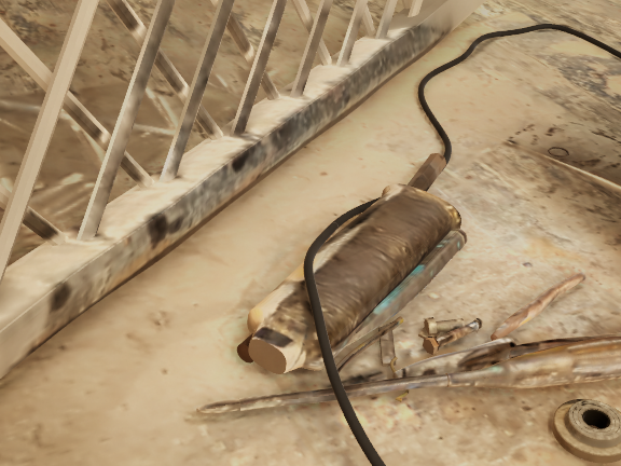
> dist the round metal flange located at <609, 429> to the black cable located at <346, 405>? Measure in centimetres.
19.1
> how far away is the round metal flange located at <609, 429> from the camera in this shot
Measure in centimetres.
65.4
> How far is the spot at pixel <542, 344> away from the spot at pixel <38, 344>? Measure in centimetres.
38.2
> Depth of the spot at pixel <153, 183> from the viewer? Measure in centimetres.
74.4
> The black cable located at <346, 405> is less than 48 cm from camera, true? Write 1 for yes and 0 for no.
0
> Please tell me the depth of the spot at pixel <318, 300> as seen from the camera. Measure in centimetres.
70.0
